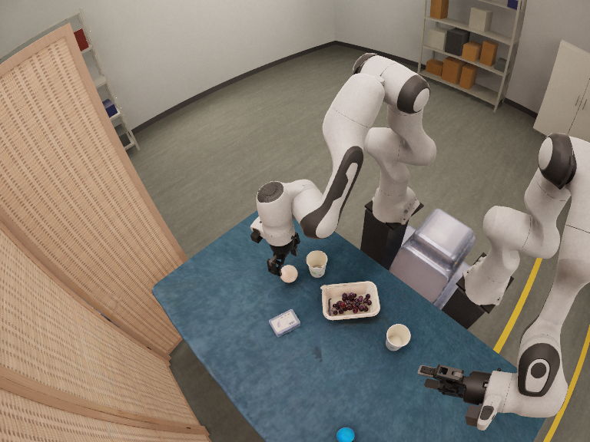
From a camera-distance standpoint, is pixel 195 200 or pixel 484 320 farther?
pixel 195 200

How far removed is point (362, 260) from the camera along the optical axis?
42.90 inches

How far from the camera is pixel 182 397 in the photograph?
1376mm

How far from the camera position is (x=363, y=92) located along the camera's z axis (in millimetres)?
616

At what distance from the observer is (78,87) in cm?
69.4

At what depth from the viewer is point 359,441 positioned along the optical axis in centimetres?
68.6

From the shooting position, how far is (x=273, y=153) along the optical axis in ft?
9.204

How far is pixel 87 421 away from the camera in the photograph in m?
0.533

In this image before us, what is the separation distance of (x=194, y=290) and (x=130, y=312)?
1.508ft

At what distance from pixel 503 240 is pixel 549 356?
1.281 feet

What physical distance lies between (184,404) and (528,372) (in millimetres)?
1556

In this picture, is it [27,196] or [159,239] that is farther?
[159,239]

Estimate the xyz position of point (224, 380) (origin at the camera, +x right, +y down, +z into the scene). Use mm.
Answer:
(-222, 505, 843)

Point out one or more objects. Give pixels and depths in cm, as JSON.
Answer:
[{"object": "plastic box", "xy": [283, 319], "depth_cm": 93.9}, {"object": "white paper cup", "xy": [317, 257], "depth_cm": 106.4}]

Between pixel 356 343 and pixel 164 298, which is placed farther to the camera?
pixel 164 298

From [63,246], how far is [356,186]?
207.8cm

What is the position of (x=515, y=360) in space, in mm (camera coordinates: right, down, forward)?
(1332, 844, 1349)

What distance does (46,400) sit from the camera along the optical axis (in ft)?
1.444
